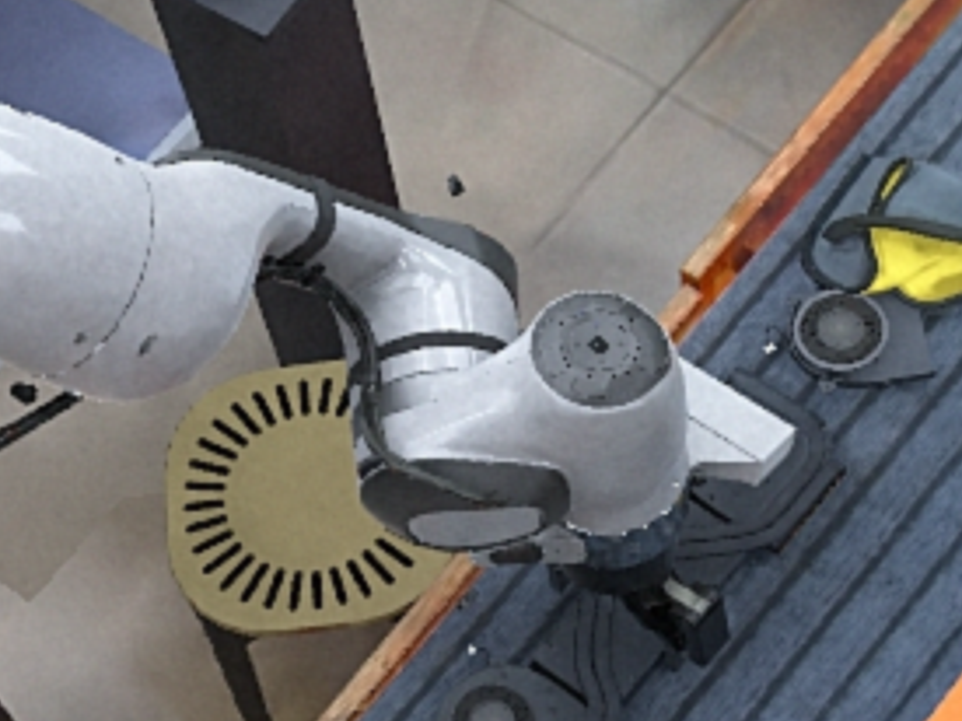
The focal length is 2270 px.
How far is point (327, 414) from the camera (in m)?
1.951
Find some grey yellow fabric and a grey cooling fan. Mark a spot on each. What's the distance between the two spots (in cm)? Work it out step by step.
Grey yellow fabric: pixel (893, 232), depth ≈ 153.9 cm
Grey cooling fan: pixel (869, 348), depth ≈ 151.3 cm
Difference in the image plane ≈ 8.4 cm
Depth difference = 153.9 − 151.3 = 2.6 cm
Distance = √(difference in the image plane² + depth difference²) = √(8.4² + 2.6²) = 8.8 cm
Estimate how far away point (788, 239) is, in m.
1.563
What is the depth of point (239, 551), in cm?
191.4
